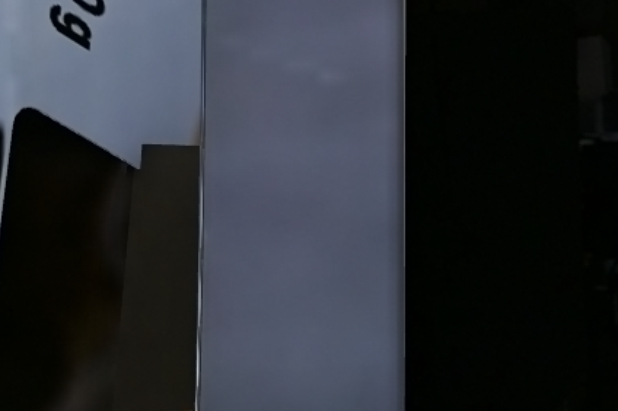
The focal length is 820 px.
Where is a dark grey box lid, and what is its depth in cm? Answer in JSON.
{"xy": [296, 112], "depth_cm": 12.4}
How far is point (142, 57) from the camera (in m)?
0.223
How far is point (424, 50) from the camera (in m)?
0.406
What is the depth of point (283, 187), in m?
0.124
